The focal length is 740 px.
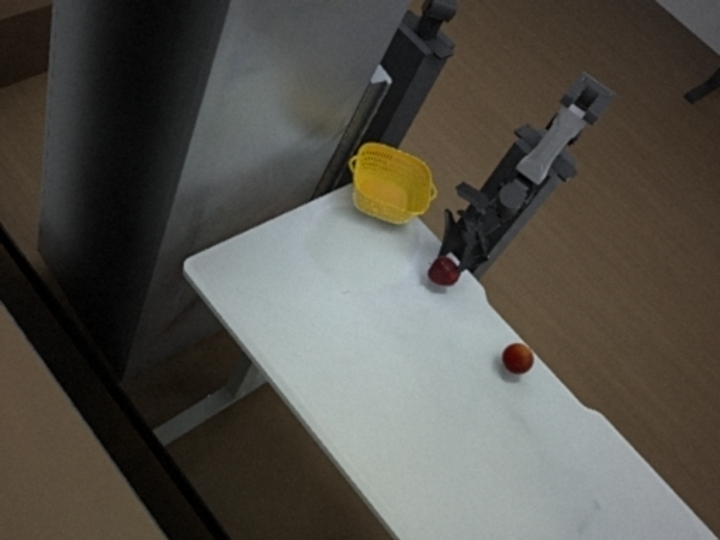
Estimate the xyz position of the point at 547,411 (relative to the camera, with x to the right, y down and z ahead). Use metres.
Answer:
(0.417, 0.314, 1.654)

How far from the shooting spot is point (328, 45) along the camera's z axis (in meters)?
1.409

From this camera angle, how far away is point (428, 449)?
4.887 ft

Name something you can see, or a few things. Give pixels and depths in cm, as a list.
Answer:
- yellow plastic basket (374, 184): 187.8 cm
- fridge door (350, 139): 182.7 cm
- dark red apple (443, 273): 170.4 cm
- orange-red fruit (513, 353): 163.4 cm

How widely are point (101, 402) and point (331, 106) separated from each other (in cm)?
110.7

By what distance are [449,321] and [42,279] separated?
1.300m

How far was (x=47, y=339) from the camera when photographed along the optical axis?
216.1 centimetres

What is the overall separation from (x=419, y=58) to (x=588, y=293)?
1.441m

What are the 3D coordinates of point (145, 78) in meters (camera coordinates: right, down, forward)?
(-0.402, -0.359, 1.395)

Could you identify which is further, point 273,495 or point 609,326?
point 609,326

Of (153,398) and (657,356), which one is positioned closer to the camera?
(153,398)

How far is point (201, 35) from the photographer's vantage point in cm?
121.0

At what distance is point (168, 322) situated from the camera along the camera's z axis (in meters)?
1.998

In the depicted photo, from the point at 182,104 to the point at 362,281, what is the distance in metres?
0.574

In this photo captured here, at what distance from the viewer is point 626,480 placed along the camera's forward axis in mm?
1620

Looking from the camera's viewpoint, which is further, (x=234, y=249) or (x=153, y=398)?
(x=153, y=398)

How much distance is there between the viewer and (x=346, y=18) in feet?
4.517

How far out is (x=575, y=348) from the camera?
2.895 m
